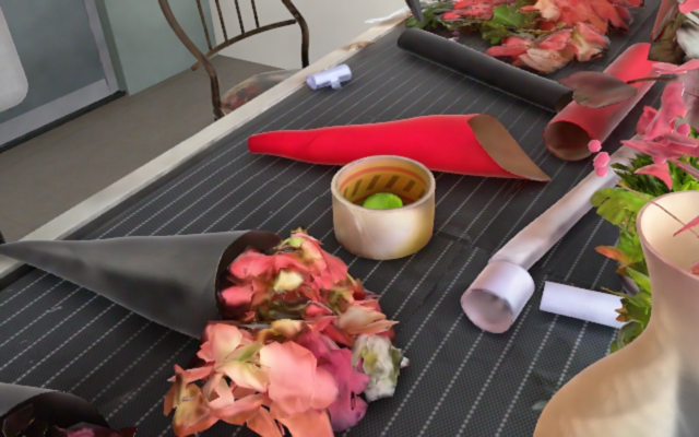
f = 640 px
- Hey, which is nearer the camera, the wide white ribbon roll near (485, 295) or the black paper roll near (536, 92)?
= wide white ribbon roll
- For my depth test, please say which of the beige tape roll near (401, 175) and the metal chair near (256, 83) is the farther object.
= metal chair
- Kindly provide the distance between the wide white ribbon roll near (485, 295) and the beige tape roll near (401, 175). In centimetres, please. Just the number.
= 14.3
